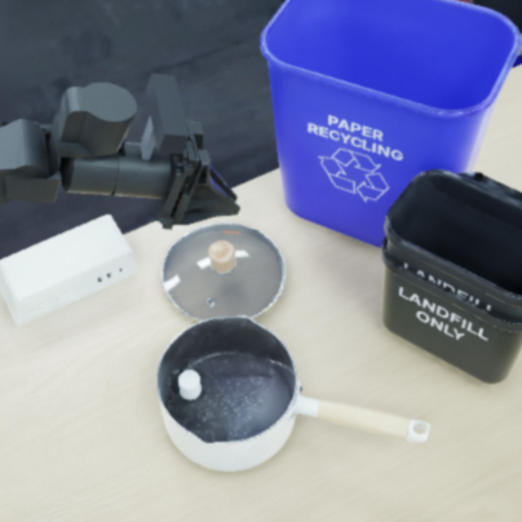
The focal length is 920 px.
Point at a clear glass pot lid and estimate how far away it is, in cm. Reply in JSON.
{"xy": [244, 256], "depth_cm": 125.7}
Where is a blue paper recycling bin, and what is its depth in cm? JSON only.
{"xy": [380, 61], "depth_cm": 126.8}
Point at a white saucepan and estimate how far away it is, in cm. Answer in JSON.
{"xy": [243, 349], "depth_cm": 117.1}
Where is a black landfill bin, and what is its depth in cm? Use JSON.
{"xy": [448, 234], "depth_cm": 114.5}
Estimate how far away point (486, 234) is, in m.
1.104
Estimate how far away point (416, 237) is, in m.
1.164
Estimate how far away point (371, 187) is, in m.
1.184
